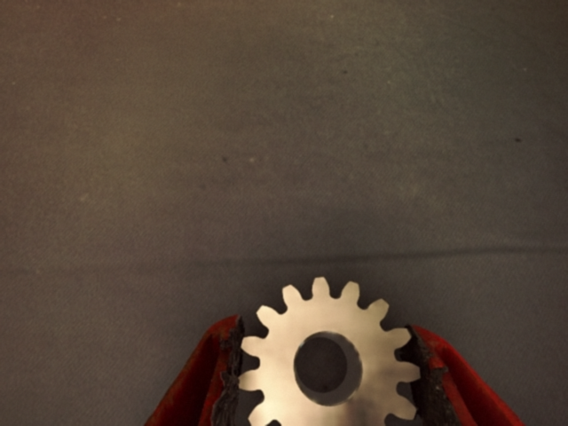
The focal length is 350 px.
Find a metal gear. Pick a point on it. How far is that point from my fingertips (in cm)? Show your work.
Where the fingertips would meet: at (323, 341), depth ≈ 10.0 cm
Metal gear: at (288, 330), depth ≈ 8.4 cm
Forward = object depth - fingertip depth = 8.4 - 10.0 = -1.6 cm
Right of the fingertips ≈ -1.0 cm
Down from the fingertips ≈ -0.8 cm
Straight-line distance = √(forward² + right² + down²) = √((-1.6)² + (-1.0)² + (-0.8)²) = 2.0 cm
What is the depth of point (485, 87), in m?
0.16
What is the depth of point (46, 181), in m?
0.14
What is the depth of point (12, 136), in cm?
14.6
